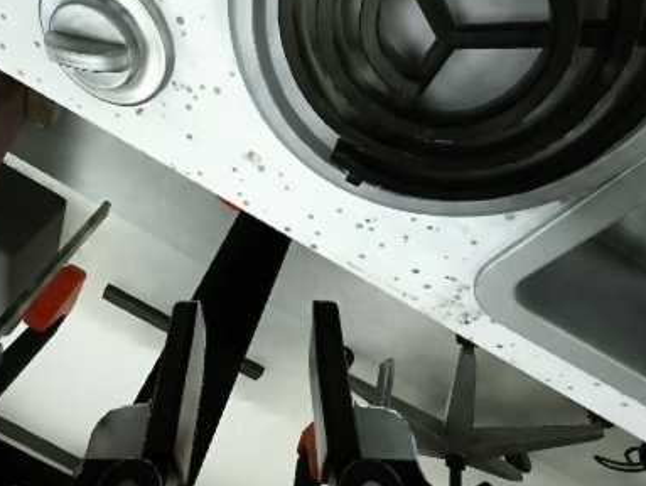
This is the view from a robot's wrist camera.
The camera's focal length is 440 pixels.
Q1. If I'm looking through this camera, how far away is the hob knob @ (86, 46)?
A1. About 13.6 cm

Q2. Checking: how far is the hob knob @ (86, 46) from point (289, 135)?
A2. About 7.7 cm

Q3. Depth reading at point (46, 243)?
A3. About 117.7 cm

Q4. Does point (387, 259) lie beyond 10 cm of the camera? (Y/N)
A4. Y

